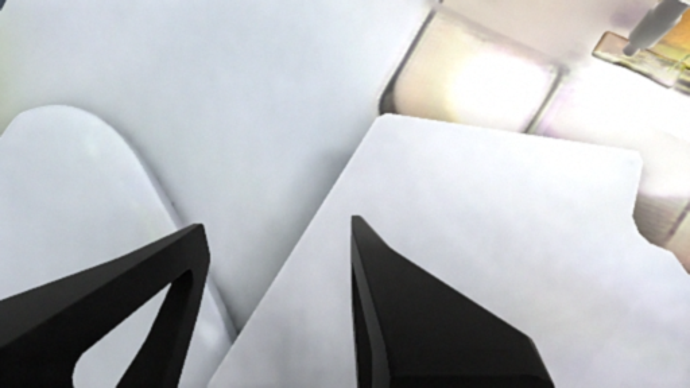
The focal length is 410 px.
distance camera to pixel (x=423, y=287): 6.8 centimeters
pixel (x=395, y=225) ↔ pixel (x=654, y=278) distance: 9.4 centimeters
pixel (x=115, y=294) depth estimate: 7.9 centimeters
